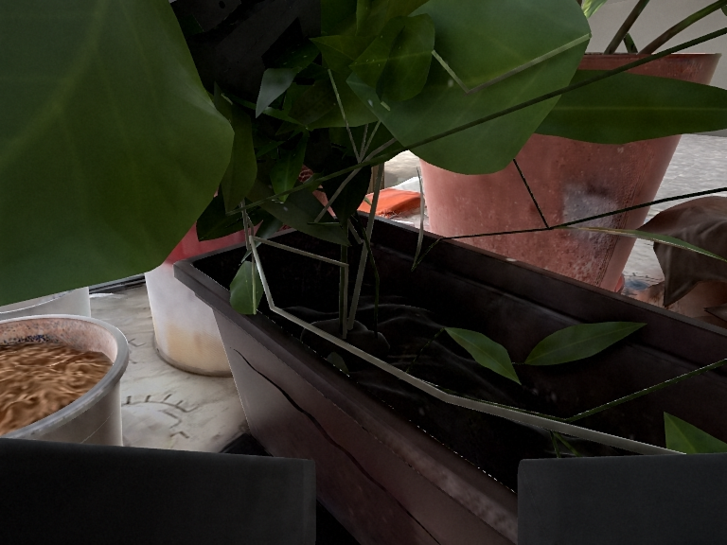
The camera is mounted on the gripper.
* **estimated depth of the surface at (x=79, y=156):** 11.4 centimetres.
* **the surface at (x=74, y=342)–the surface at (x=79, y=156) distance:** 21.7 centimetres.
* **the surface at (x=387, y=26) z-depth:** 19.1 centimetres.
